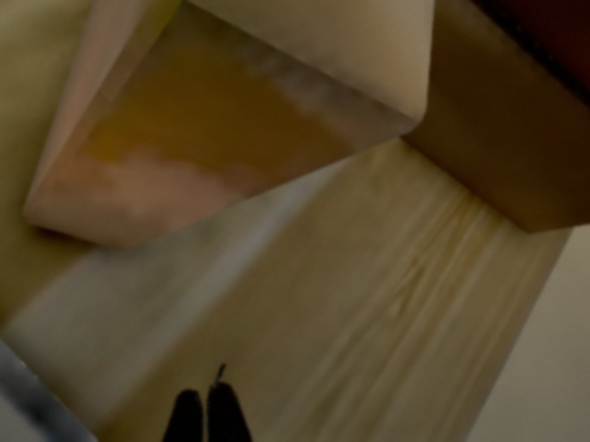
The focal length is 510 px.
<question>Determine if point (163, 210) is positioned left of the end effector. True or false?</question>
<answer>true</answer>
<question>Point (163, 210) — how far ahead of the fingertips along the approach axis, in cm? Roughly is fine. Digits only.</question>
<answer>6</answer>
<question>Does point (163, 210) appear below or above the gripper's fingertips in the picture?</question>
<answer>above</answer>
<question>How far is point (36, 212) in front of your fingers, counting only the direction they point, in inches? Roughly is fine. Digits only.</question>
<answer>3</answer>
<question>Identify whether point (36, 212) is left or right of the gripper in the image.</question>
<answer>left</answer>
